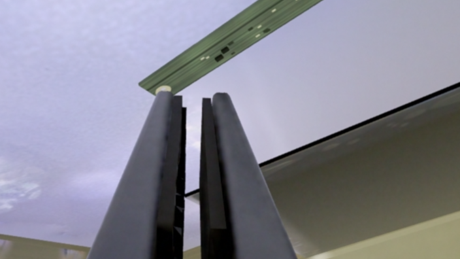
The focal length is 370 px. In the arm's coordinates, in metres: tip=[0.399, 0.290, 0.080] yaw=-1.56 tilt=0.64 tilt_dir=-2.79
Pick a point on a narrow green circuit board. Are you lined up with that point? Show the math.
Narrow green circuit board: pixel (251, 26)
Where the gripper would land, going straight down: (171, 63)
Gap right in the picture ≈ 0.022 m
Gap up in the picture ≈ 0.009 m
Picture right, in the arm's axes = (cos(yaw), sin(yaw)) = (cos(-1.56), sin(-1.56)) = (0.011, -1.000)
Picture up, in the arm's axes = (-sin(yaw), cos(yaw)) = (1.000, 0.011)
Move = gap right × picture right + gap up × picture up = 0.022 × (0.011, -1.000) + 0.009 × (1.000, 0.011) = (0.009, -0.022) m
Target = tip + move = (0.399, 0.290) + (0.009, -0.022) = (0.408, 0.268) m
Length of the move = √(0.009² + (-0.022)²) = 0.024 m
Lined up (within 0.02 m)? 0.024 ≥ 0.02, so no
